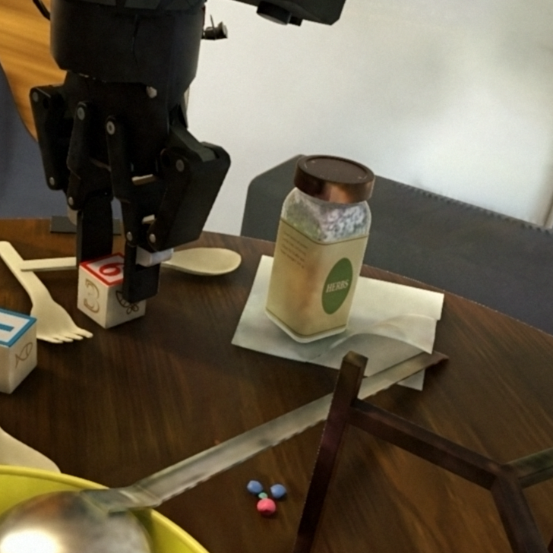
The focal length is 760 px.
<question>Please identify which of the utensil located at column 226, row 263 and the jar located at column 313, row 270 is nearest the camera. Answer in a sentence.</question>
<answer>Of the utensil located at column 226, row 263 and the jar located at column 313, row 270, the shallower in depth is the jar.</answer>
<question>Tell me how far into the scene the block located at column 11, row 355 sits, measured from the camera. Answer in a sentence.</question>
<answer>The range from the camera to the block located at column 11, row 355 is 36.6 cm.</answer>
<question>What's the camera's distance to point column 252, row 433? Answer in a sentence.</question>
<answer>The picture puts point column 252, row 433 at a depth of 30.0 cm.</answer>
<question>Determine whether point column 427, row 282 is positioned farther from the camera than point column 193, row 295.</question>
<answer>Yes</answer>
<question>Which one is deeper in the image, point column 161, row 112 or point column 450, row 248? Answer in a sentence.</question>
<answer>Of point column 450, row 248 and point column 161, row 112, the one farther from the camera is point column 450, row 248.</answer>
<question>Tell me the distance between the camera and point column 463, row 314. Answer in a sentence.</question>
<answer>The picture puts point column 463, row 314 at a depth of 52.4 cm.</answer>
